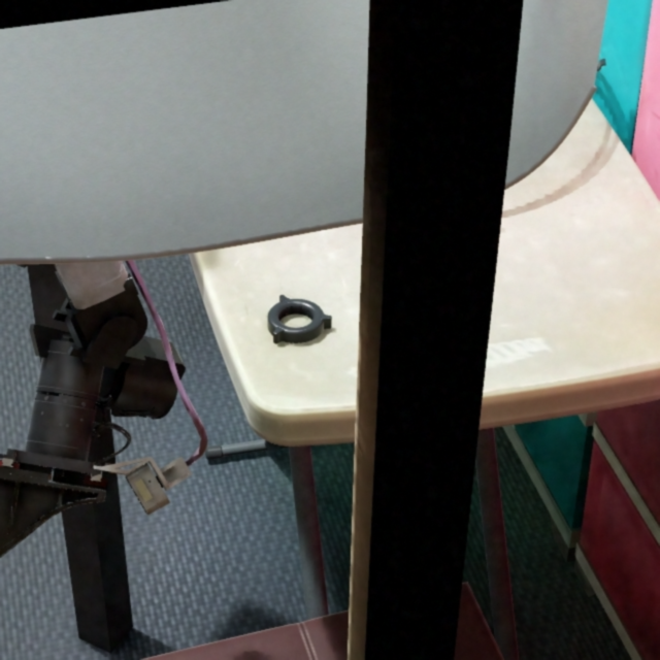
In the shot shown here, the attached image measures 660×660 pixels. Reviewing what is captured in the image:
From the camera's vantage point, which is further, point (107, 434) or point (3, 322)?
point (3, 322)

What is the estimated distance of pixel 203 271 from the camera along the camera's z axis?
5.182 feet

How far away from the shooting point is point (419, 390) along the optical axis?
2.918 ft

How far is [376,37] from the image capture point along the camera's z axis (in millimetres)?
769

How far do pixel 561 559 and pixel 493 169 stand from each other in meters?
1.531

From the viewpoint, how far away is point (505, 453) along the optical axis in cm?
243.1

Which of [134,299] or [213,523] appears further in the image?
[213,523]

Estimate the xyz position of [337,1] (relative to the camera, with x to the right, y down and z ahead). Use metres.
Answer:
(0.004, -0.169, 0.819)

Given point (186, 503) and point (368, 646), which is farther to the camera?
point (186, 503)

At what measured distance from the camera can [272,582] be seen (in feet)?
7.276

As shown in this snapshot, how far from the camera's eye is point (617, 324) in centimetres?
151.7

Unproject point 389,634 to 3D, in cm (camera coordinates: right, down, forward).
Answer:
(3.8, 19.5, 101.7)

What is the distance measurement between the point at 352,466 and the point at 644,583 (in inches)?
21.67

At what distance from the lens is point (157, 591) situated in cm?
220.0

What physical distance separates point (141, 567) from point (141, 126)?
59.21 inches

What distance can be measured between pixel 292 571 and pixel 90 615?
30.4 cm

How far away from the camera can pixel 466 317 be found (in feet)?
2.839

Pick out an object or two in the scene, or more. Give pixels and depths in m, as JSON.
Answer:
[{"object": "black ring nut", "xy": [286, 303], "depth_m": 1.515}]
